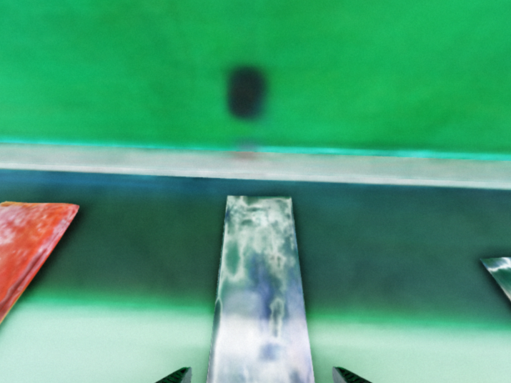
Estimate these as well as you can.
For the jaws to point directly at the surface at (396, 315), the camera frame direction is up.
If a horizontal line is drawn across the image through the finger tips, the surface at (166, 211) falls above it.
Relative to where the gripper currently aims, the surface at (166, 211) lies 112 mm to the left and 108 mm up.
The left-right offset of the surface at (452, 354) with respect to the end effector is 154 mm to the right.
